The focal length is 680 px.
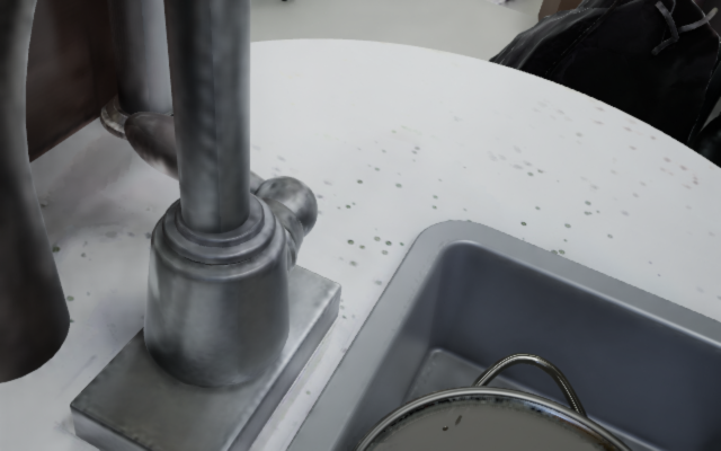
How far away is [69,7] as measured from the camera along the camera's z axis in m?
0.295

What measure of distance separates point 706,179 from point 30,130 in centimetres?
35.1

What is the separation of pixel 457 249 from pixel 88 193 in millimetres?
168

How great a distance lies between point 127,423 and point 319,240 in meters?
0.121

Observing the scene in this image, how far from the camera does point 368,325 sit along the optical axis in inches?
10.52

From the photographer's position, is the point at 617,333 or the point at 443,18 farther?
the point at 443,18

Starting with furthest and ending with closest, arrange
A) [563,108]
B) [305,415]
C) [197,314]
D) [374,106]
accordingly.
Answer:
[563,108] → [374,106] → [305,415] → [197,314]

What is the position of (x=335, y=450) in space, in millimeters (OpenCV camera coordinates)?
(-8, 75, 228)

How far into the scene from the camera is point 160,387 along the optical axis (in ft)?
0.710

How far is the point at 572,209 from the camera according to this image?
34.5cm

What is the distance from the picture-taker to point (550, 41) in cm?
106.2

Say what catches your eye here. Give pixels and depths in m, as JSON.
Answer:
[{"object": "tap spout", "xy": [203, 78], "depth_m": 0.155}]

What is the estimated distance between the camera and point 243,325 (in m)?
0.201

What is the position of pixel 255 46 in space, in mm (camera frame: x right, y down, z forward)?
(-64, -109, 416)

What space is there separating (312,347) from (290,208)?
54 mm

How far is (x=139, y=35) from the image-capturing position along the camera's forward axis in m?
0.304

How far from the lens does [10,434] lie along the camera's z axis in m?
0.216

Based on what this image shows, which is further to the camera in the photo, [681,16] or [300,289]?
[681,16]
